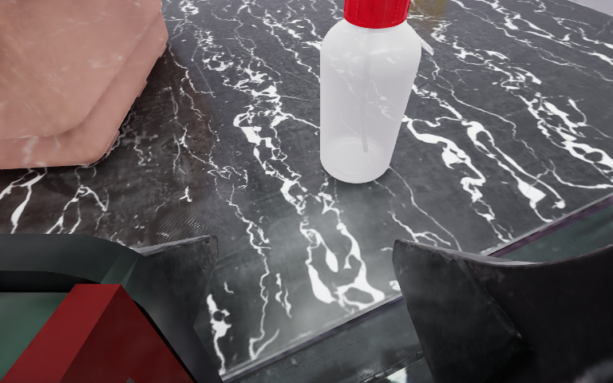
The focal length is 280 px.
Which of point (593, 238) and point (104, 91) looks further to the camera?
point (104, 91)

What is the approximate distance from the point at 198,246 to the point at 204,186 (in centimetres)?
12.3

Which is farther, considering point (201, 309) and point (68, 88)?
point (68, 88)

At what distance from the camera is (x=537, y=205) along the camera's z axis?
0.206m

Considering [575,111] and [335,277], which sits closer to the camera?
[335,277]

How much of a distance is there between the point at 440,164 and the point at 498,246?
0.077 metres

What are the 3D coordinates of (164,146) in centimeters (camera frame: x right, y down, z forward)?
(-13.4, -4.2, 26.0)

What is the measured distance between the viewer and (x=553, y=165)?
228 mm

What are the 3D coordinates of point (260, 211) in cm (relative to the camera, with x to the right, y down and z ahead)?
(-3.5, 1.5, 21.2)

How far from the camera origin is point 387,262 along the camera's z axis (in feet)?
0.601

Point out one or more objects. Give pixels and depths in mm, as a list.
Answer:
- white wash bottle [353,66]: 147 mm

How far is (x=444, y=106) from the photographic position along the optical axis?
280mm

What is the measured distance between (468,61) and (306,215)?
0.286 m

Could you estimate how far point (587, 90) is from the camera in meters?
0.287

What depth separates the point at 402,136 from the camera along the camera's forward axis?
255 millimetres

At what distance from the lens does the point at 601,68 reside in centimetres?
31.0

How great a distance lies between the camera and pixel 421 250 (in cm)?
10.5

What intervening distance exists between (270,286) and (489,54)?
1.218 feet
